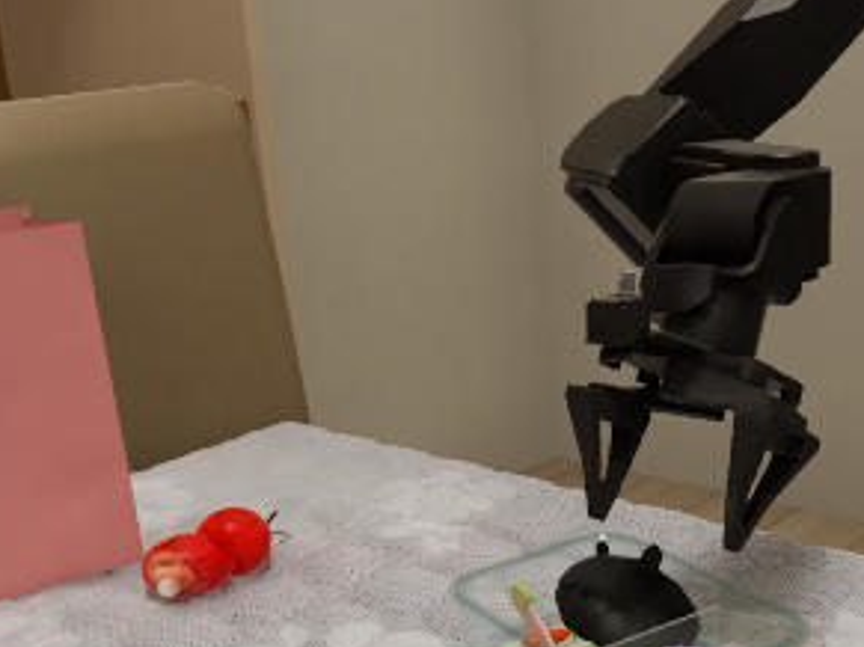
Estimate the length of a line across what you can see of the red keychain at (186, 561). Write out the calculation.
True span ≈ 9.8 cm
Opposite edges: (142, 581), (269, 526)
Span in the image = √((269 - 142)² + (581 - 526)²) = 138 px
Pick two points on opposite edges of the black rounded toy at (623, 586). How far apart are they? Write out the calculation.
True span ≈ 6.6 cm
Opposite edges: (558, 611), (662, 572)
Span in the image = √((662 - 558)² + (611 - 572)²) = 111 px
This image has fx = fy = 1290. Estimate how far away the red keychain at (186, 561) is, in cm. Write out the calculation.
Depth = focal length · true span / span in the image = 1290 · 9.8 / 138 = 91.6 cm
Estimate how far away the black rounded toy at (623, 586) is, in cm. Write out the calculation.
Depth = focal length · true span / span in the image = 1290 · 6.6 / 111 = 76.7 cm
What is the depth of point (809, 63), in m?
1.022
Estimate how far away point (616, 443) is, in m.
0.784
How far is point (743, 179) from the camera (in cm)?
74.1
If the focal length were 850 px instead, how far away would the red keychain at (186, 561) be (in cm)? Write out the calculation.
Depth = focal length · true span / span in the image = 850 · 9.8 / 138 = 60.4 cm
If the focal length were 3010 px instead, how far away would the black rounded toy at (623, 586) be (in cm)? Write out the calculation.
Depth = focal length · true span / span in the image = 3010 · 6.6 / 111 = 179.0 cm
